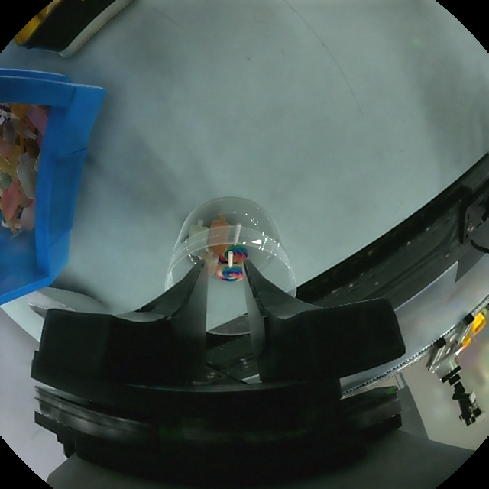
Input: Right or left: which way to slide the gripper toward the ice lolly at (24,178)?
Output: Left
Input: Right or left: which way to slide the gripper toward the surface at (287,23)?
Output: Right
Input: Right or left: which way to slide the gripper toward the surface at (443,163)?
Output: Right
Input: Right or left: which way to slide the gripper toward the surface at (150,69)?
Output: Left
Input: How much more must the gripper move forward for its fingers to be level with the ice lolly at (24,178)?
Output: Approximately 16mm
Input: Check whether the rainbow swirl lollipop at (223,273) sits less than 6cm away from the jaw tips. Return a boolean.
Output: True
